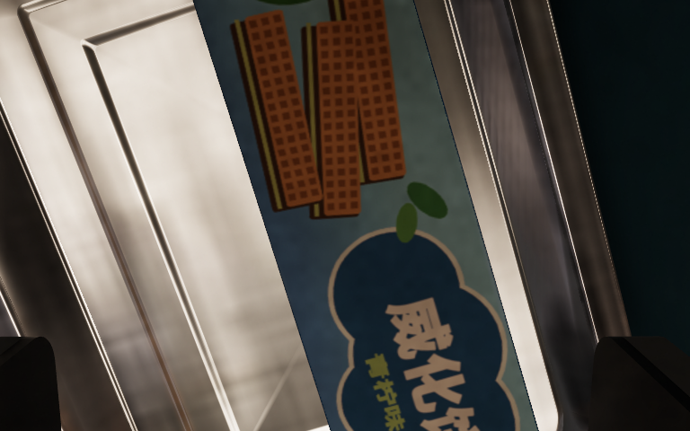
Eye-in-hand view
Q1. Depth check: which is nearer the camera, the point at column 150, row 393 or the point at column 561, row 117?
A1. point at column 561, row 117

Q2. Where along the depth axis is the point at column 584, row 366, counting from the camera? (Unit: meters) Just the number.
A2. 0.209

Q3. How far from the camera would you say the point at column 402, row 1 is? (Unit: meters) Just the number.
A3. 0.154

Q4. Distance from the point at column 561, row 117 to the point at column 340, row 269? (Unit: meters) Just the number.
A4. 0.079

